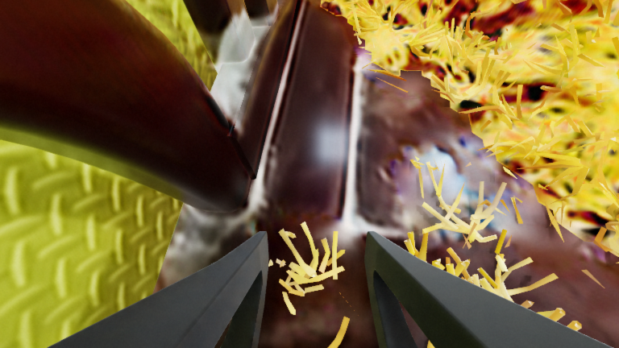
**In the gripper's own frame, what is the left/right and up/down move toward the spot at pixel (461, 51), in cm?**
Shift 7.8 centimeters to the right and 6.7 centimeters up.

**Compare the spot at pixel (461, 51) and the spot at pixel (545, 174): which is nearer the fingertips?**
That's the spot at pixel (545, 174).

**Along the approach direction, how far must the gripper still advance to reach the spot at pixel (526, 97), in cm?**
About 4.7 centimeters.

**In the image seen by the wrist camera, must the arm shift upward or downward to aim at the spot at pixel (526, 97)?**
That's a move up.

